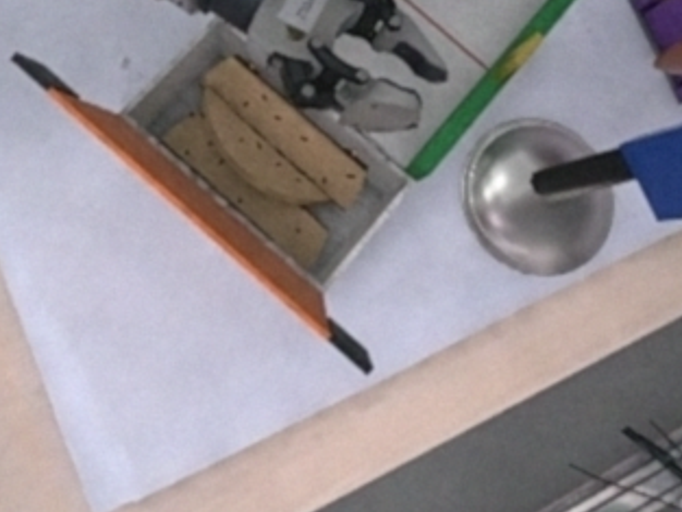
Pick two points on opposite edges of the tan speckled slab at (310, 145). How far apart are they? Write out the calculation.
Actual size ≈ 16.1 cm
Edges: (218, 64), (360, 189)
Size in pixels = √((360 - 218)² + (189 - 64)²) = 189 px
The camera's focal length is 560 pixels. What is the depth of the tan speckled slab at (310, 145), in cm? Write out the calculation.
Depth = focal length · actual size / size in pixels = 560 · 16.1 / 189 = 47.7 cm
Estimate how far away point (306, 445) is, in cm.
49.1
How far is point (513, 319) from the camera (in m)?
0.528
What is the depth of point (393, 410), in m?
0.503
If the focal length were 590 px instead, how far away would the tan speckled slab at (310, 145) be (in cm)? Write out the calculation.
Depth = focal length · actual size / size in pixels = 590 · 16.1 / 189 = 50.3 cm
